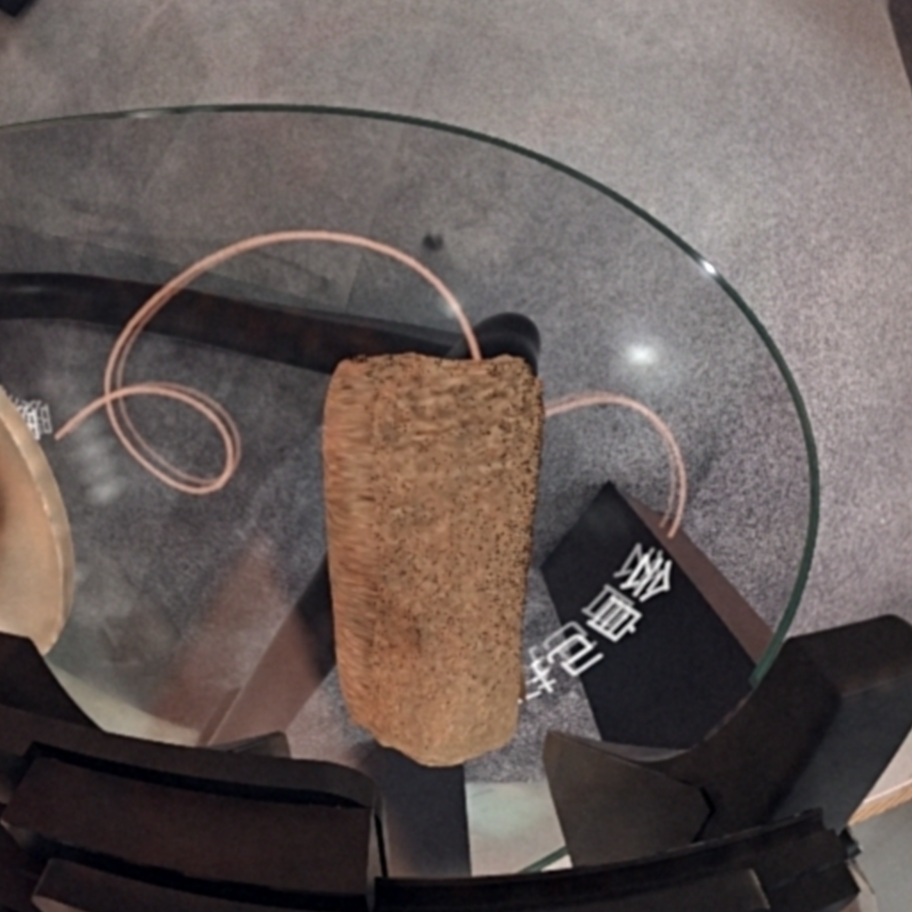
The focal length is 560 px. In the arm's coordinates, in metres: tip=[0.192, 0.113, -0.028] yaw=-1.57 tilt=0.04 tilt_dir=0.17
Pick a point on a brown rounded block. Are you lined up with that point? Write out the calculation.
Brown rounded block: pixel (408, 435)
Where the gripper would land: (418, 623)
Error right in the picture ≈ -0.003 m
Error up in the picture ≈ 0.073 m
Picture right, in the arm's axes = (cos(yaw), sin(yaw)) = (cos(-1.57), sin(-1.57)) = (0.001, -1.000)
Picture up, in the arm's axes = (-sin(yaw), cos(yaw)) = (1.000, 0.001)
Move = error right × picture right + error up × picture up = -0.003 × (0.001, -1.000) + 0.073 × (1.000, 0.001) = (0.073, 0.003) m
Goal = tip + move = (0.192, 0.113) + (0.073, 0.003) = (0.265, 0.116) m
Distance to move = √(0.073² + 0.003²) = 0.073 m
Lined up (within 0.02 m)? 0.073 ≥ 0.02, so no
